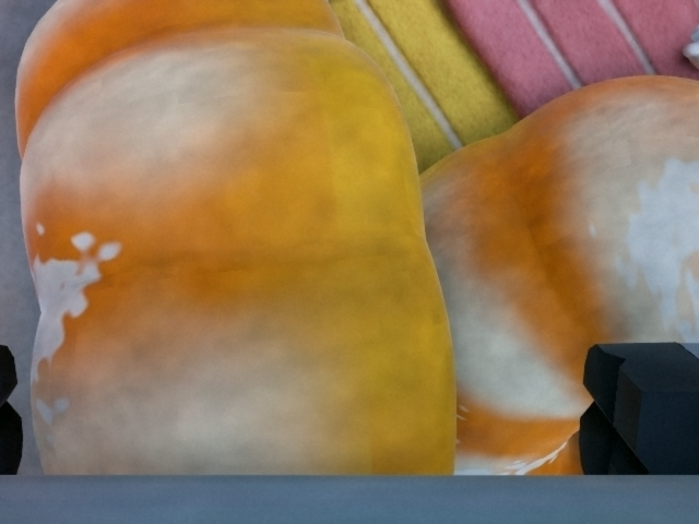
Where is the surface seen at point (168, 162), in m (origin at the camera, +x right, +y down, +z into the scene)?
(-0.017, -0.009, 0.074)

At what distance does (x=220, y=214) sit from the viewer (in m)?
0.074

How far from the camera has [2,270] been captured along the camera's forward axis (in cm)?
14.7

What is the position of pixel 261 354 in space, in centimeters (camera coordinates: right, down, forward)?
(-0.8, 0.8, 7.1)

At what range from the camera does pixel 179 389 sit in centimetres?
7.0

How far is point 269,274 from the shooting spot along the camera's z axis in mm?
74

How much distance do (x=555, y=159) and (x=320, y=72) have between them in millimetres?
43

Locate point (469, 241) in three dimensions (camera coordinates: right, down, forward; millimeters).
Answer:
(17, -3, 111)

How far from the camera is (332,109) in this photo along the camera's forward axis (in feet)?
0.258

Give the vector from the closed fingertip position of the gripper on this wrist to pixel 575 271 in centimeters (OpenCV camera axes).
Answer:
(3.6, -1.6, 0.6)

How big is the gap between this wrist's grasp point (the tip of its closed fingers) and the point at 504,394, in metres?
0.030

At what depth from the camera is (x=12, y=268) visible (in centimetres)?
14.9

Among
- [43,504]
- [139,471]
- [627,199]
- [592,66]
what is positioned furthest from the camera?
[592,66]

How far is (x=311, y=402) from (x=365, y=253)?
1.5 centimetres

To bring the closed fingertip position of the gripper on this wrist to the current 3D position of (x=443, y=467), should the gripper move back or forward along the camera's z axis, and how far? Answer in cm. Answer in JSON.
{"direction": "back", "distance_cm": 1.9}

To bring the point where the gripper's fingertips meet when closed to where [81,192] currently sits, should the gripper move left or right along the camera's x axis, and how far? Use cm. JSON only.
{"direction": "left", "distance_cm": 2.0}

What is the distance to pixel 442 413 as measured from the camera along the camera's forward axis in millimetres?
78

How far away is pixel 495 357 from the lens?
10.8cm

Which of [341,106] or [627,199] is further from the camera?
[627,199]

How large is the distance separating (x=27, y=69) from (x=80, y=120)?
0.072ft

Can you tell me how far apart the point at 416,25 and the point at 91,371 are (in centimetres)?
9.1

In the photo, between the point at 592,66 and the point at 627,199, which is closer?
the point at 627,199

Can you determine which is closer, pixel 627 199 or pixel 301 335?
pixel 301 335

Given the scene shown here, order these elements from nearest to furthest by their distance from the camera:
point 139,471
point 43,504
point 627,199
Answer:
point 43,504
point 139,471
point 627,199

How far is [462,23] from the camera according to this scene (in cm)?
13.6
